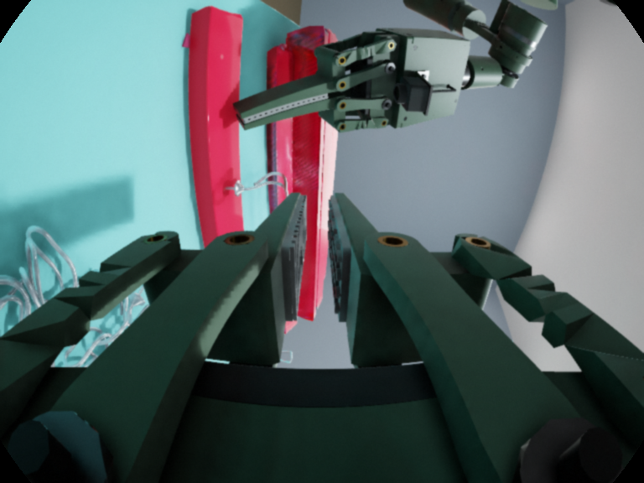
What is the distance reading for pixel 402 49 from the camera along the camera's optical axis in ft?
0.537

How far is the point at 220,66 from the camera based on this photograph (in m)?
0.138

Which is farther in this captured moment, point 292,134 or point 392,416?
point 292,134

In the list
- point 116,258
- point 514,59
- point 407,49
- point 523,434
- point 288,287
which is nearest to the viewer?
point 523,434

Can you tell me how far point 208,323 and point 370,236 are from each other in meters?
0.035

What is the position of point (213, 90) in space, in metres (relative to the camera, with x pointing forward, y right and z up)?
(0.141, -0.071, 0.099)

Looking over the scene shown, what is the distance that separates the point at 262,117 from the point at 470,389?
0.187 meters

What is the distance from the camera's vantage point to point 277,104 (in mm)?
162

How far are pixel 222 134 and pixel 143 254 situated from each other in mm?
153

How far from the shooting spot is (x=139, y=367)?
0.058 ft

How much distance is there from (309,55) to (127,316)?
27.9cm

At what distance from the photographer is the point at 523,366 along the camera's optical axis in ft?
0.058

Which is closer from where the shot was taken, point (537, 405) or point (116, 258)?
point (537, 405)

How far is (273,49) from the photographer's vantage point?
209 millimetres

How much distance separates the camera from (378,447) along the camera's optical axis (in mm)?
17

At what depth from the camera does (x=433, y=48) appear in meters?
0.168

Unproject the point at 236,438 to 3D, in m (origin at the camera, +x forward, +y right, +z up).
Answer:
(0.017, -0.007, -0.017)
